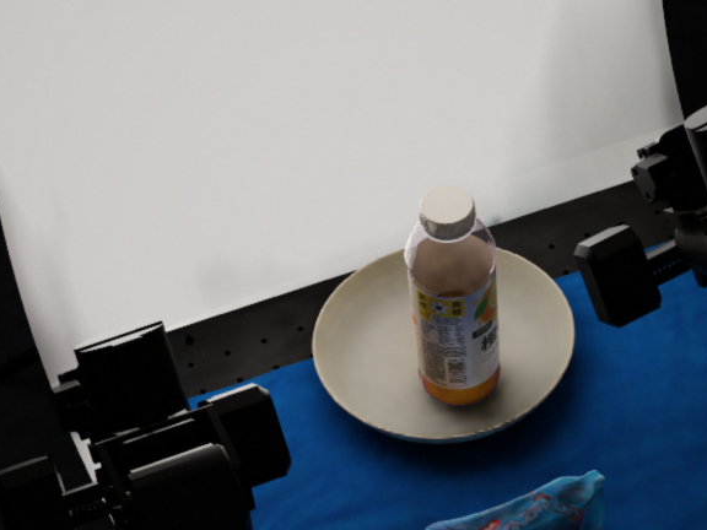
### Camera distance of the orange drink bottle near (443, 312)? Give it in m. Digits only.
2.78

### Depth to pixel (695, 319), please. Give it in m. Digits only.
2.91

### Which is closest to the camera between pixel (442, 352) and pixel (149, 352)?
pixel (149, 352)

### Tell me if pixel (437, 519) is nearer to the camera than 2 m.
no

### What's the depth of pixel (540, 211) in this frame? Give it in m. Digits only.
3.00

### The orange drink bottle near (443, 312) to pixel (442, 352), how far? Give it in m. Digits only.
0.05

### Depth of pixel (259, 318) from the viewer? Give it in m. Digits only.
2.95

